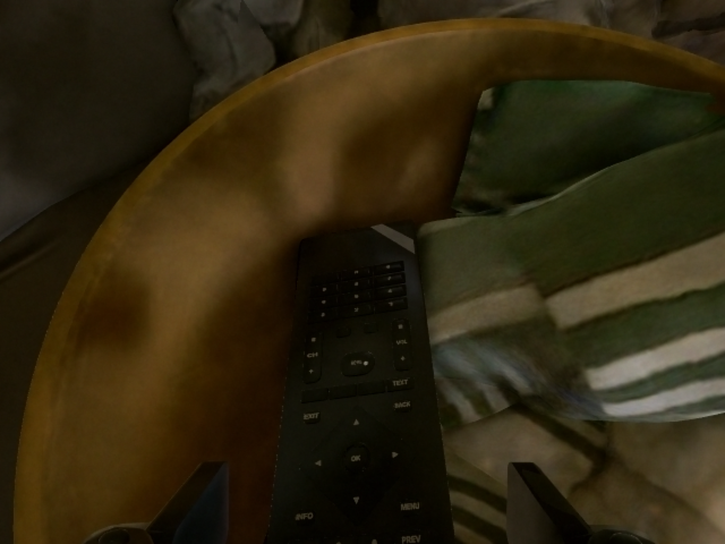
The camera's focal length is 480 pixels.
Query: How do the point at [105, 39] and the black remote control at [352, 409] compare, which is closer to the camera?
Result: black remote control at [352, 409]
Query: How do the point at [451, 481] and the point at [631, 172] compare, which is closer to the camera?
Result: point at [631, 172]
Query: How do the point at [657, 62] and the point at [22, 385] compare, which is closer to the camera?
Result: point at [657, 62]
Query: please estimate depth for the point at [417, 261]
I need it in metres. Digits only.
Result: 0.204
